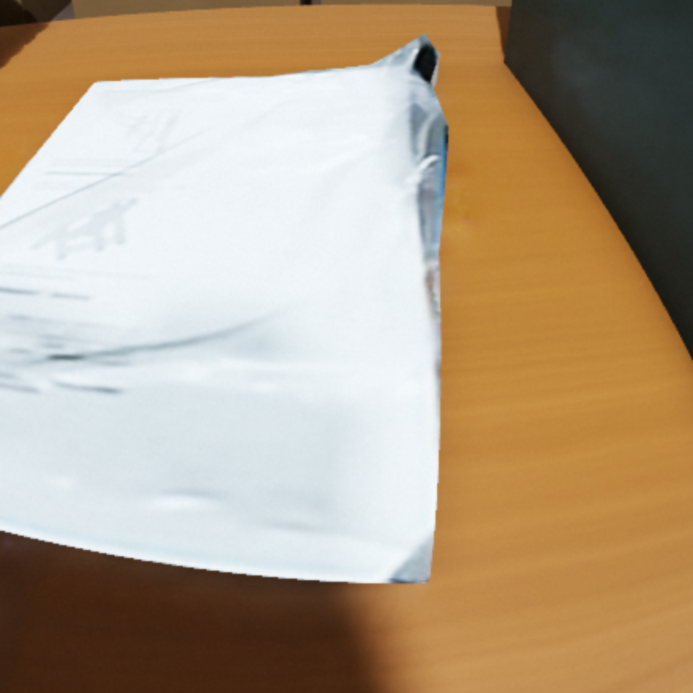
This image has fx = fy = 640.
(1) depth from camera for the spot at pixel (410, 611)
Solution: Roughly 4.9 inches.
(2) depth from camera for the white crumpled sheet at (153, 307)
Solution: Roughly 6.6 inches.
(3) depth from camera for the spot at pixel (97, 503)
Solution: Roughly 5.1 inches.
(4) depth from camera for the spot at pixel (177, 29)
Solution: Roughly 12.3 inches.
